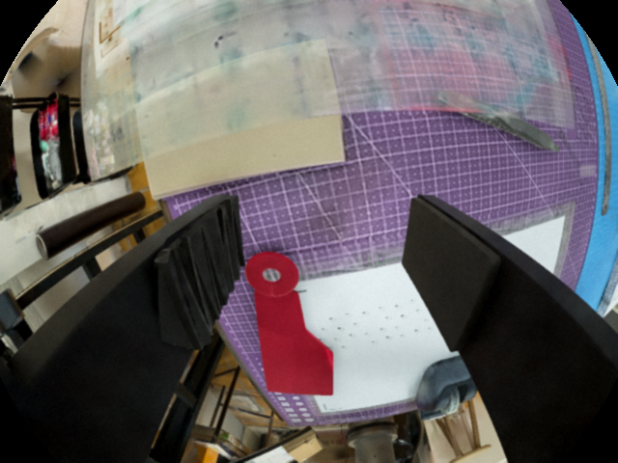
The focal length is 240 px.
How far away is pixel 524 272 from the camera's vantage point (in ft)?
0.093

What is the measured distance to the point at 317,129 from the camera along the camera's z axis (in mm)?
129

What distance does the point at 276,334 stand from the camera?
0.184 metres

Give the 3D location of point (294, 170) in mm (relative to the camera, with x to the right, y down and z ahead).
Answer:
(-9, -38, 142)

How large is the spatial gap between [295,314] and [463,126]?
0.185 m

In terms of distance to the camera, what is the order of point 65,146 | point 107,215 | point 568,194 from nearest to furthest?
point 568,194, point 65,146, point 107,215

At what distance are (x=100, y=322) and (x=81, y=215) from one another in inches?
39.65

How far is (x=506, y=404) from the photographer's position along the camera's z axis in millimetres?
24

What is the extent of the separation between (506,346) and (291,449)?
1270 millimetres

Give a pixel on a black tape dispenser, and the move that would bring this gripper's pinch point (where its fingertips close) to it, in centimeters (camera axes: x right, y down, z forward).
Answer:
[454, 383], offset (14.2, 15.4, 8.8)

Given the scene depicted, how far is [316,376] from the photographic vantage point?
205mm

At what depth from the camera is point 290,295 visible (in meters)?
0.169

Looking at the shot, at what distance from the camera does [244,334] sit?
0.636 ft

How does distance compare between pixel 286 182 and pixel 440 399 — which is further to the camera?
pixel 440 399

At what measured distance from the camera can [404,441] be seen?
111.4 centimetres

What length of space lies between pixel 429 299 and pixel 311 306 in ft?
0.412

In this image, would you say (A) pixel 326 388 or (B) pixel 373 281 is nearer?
(B) pixel 373 281

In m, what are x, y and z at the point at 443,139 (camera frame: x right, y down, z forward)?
(0.089, -0.061, 0.129)
